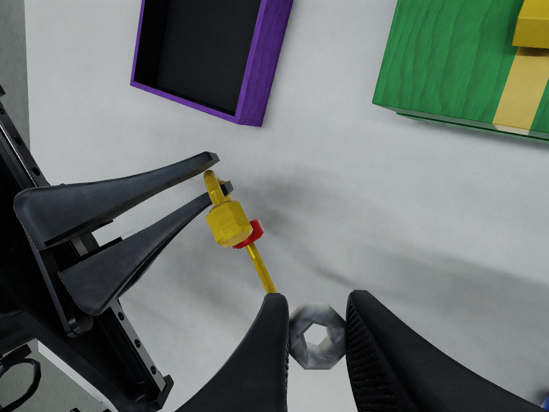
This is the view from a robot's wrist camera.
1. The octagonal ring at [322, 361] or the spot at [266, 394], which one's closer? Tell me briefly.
The spot at [266, 394] is in front.
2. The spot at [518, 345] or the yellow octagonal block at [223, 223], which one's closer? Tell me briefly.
The yellow octagonal block at [223, 223] is in front.
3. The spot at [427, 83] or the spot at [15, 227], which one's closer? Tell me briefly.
The spot at [427, 83] is in front.
